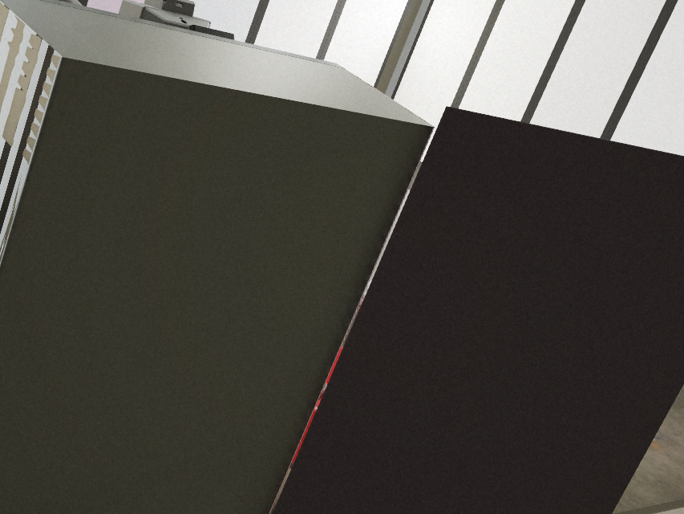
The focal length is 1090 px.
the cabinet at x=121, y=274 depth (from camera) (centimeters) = 268
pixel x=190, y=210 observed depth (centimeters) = 271
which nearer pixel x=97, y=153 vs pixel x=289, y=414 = pixel x=97, y=153
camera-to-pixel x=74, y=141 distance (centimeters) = 241
